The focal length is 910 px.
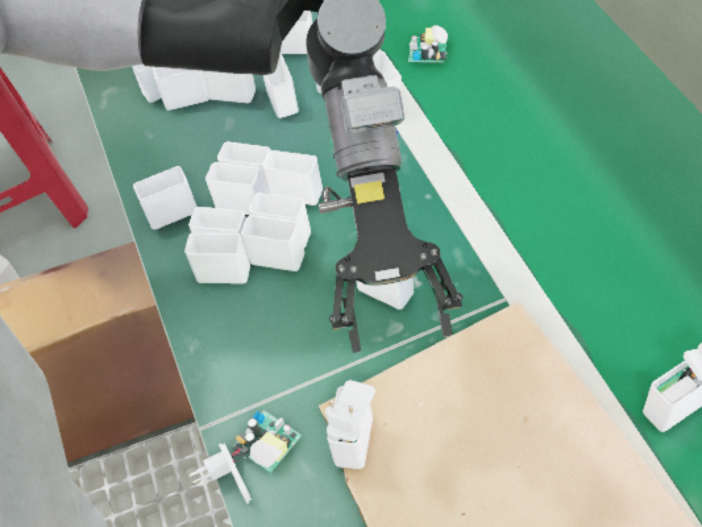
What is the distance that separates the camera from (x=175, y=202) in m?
1.08

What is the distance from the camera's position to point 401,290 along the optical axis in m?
0.97

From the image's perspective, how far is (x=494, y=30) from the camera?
1265mm

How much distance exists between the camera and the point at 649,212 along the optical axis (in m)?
1.05

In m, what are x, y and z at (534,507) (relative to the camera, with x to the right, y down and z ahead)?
(0.170, 0.227, 0.847)

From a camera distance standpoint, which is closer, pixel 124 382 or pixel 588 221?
pixel 588 221

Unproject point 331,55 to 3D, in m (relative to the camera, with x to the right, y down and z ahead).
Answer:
(-0.017, -0.180, 0.795)

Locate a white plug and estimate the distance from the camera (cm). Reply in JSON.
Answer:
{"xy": [351, 399], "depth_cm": 86.6}

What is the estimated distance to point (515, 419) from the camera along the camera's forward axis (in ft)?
2.96

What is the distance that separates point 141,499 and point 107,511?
64 millimetres

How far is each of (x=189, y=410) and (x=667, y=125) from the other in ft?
3.54

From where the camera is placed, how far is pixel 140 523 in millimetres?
1629

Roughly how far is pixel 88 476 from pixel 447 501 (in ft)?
3.47

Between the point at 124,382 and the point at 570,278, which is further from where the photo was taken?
the point at 124,382

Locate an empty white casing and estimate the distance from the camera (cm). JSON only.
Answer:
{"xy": [285, 88], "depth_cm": 116.1}

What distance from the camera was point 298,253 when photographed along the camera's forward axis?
103.3 cm

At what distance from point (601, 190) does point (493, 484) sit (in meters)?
0.40

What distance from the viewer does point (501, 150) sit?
3.707 feet

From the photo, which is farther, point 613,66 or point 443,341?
point 613,66
